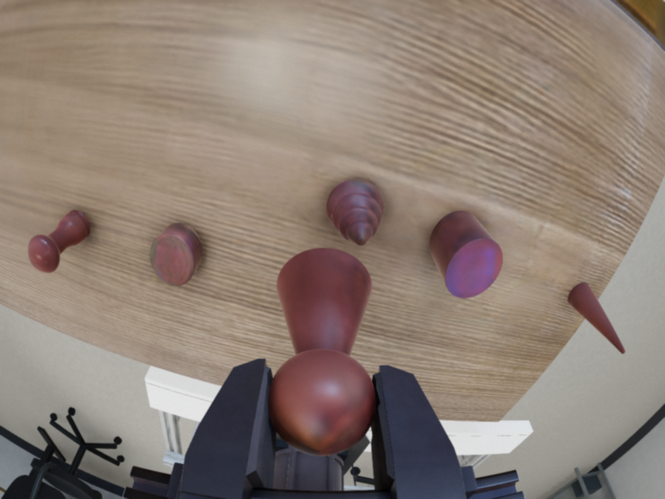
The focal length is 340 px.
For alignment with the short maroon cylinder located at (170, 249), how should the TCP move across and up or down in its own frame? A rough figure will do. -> To line the gripper up with the short maroon cylinder located at (170, 249) in its own frame, it should move 0.10 metres left and 0.02 metres down.
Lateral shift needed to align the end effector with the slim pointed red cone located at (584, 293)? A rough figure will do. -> 0.21 metres right.
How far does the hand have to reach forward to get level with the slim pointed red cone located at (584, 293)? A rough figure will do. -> Approx. 0.11 metres.
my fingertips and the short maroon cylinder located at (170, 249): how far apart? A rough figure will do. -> Around 0.15 metres to the short maroon cylinder located at (170, 249).
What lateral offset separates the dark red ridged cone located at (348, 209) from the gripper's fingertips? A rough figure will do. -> Looks like 0.01 metres right.
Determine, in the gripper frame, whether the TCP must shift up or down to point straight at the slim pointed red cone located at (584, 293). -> In the gripper's frame, pointing straight at the slim pointed red cone located at (584, 293) requires the gripper to move down.
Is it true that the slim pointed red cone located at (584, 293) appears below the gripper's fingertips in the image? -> No.
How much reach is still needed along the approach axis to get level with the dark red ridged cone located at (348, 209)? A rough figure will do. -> About 0.10 metres, forward only.
